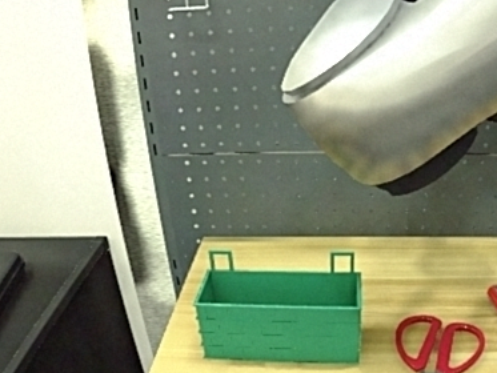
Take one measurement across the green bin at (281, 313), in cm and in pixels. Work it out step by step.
Real size ≈ 15.9 cm
Opposite edges: (193, 305), (362, 308)
Size in pixels = sqrt((362 - 193)^2 + (308 - 305)^2) = 169 px
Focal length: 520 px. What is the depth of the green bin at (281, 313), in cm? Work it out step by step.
Depth = focal length * real size / size in pixels = 520 * 15.9 / 169 = 48.9 cm
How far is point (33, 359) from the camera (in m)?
0.730
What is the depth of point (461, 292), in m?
0.604
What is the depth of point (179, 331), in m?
0.563
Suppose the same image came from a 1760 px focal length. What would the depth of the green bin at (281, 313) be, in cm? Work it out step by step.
Depth = focal length * real size / size in pixels = 1760 * 15.9 / 169 = 165.6 cm
